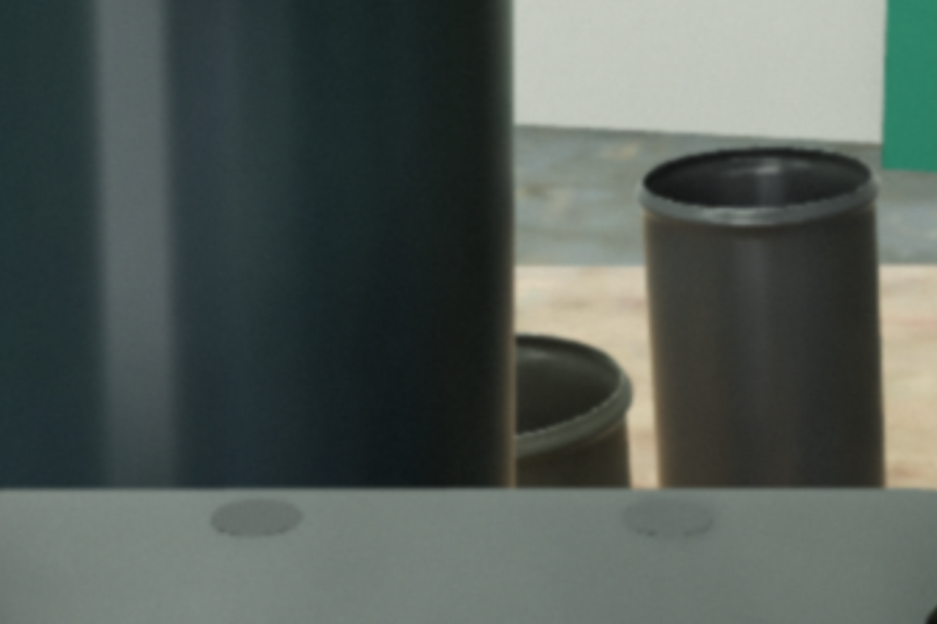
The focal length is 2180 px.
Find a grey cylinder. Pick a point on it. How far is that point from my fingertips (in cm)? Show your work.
Where the fingertips would meet: pixel (481, 225), depth ~ 20.2 cm
Grey cylinder: pixel (788, 353), depth ~ 76.1 cm
Ahead = object depth - fingertip depth = 76.1 - 20.2 = 55.9 cm
Right of the fingertips ~ 10.1 cm
Down from the fingertips ~ 10.0 cm
Straight-line distance = sqrt(ahead**2 + right**2 + down**2) = sqrt(55.9**2 + 10.1**2 + 10.0**2) = 57.7 cm
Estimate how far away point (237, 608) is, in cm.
9.6
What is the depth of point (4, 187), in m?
0.26
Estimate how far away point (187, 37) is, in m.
0.26
